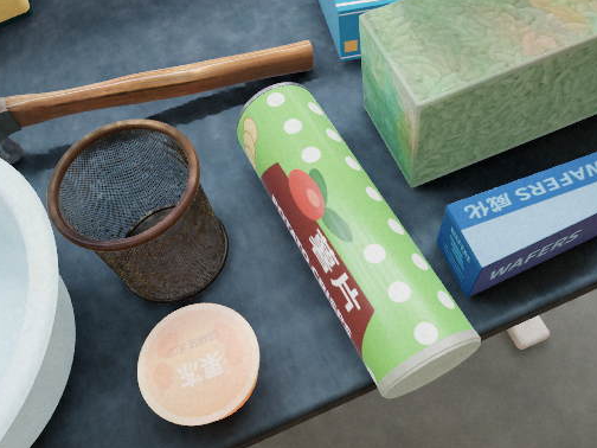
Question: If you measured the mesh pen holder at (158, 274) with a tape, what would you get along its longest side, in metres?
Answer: 0.13 m

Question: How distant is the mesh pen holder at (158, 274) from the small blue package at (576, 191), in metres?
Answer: 0.28 m

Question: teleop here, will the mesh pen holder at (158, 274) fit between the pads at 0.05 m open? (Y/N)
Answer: N

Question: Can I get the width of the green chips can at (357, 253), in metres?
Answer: 0.06 m

